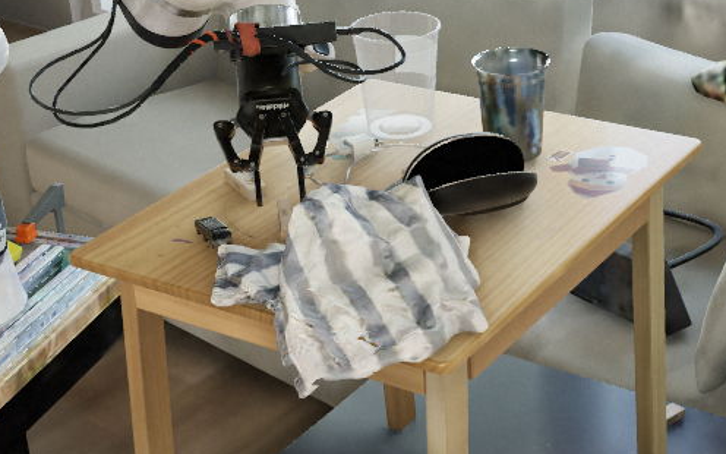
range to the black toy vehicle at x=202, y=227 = 1.77 m
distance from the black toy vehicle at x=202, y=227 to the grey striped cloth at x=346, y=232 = 0.22 m
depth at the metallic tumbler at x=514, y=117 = 1.88 m
